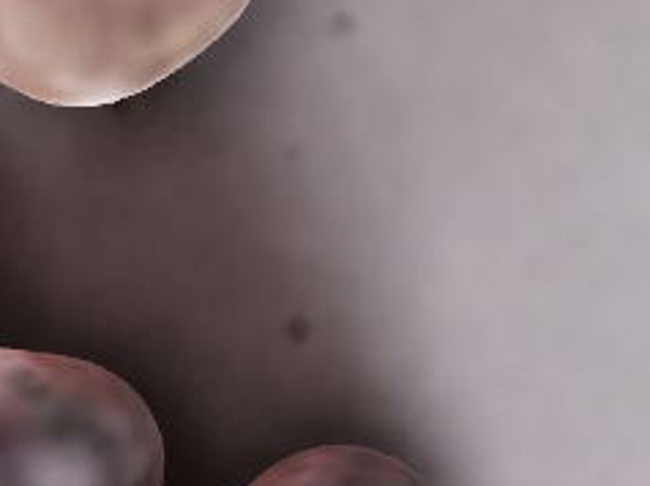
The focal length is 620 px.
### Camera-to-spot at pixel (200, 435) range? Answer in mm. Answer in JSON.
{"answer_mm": 83}

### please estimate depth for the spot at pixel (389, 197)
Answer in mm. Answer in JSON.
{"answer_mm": 73}

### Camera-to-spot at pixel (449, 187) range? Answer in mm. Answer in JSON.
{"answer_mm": 71}

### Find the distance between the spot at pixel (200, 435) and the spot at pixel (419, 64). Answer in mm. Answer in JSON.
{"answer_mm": 57}

